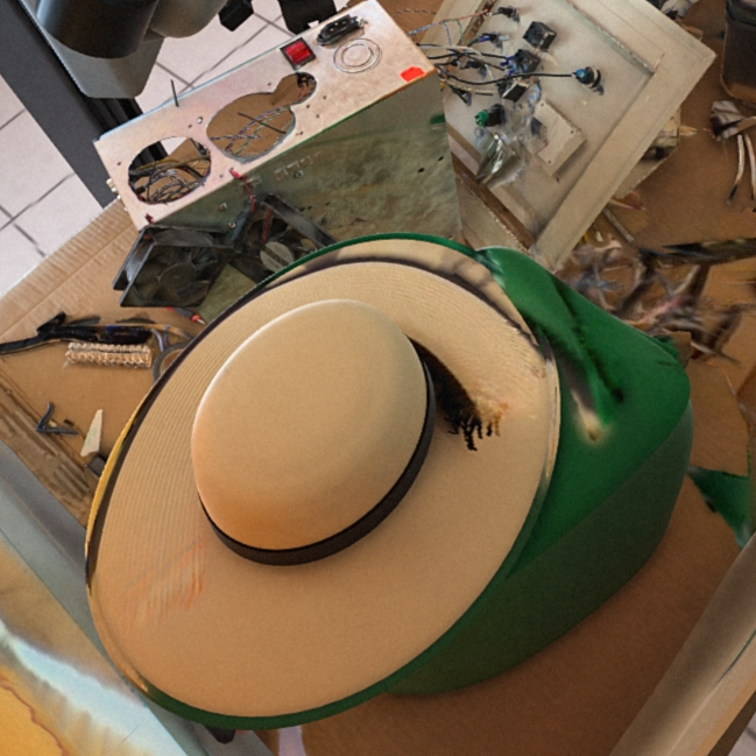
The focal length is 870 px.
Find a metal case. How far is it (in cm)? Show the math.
Location: (389, 134)
Endpoints: (106, 169), (444, 116)
Size in pixels = sqrt((444 - 106)^2 + (169 - 116)^2) = 342 px
Actual size: about 31.9 cm
Distance = focal length * actual size / size in pixels = 870 * 31.9 / 342 = 81.1 cm
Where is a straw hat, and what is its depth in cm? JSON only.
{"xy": [315, 403], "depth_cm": 49.9}
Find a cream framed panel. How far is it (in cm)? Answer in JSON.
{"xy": [551, 66], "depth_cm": 99.2}
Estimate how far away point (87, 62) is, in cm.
110.7
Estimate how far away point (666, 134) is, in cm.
104.3
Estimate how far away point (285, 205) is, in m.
0.79
